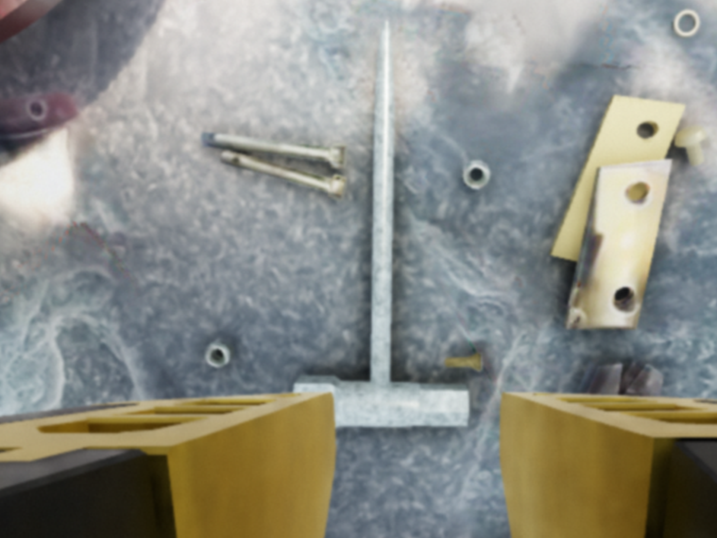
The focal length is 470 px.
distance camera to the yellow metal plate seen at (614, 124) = 17.1 centimeters
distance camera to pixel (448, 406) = 18.0 centimeters
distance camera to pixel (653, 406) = 5.0 centimeters
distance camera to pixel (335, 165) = 18.8 centimeters
